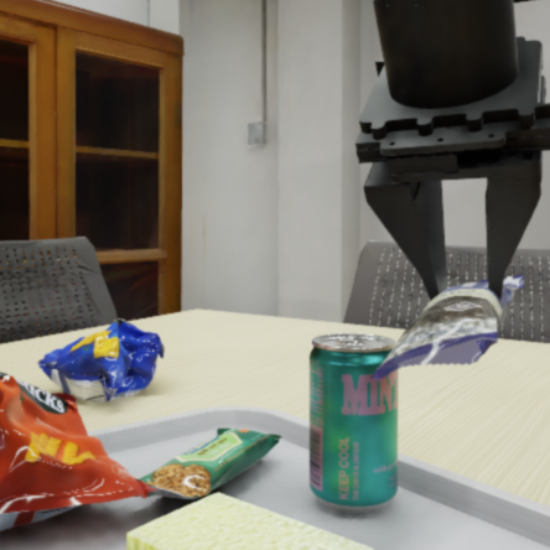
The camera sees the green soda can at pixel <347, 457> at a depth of 429 millimeters.
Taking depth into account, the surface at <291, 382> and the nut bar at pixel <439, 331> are 555 millimeters apart.
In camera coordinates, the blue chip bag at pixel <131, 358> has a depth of 735 millimeters.
